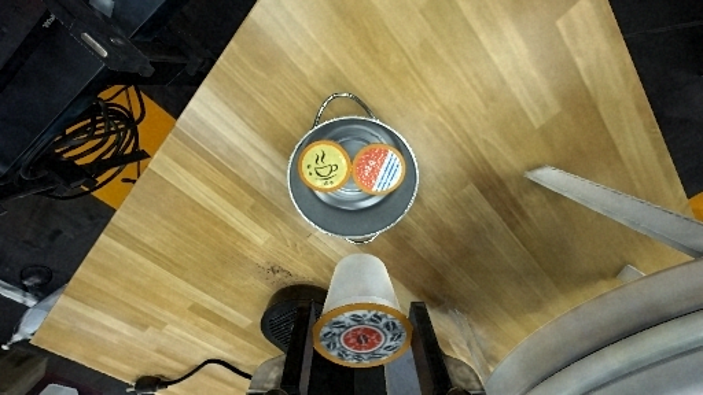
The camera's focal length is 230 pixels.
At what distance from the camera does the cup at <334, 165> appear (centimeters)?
about 21.8 cm

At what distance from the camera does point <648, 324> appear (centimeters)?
about 11.4 cm

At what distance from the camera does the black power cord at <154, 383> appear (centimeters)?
about 44.2 cm

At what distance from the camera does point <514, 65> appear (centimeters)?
about 22.0 cm

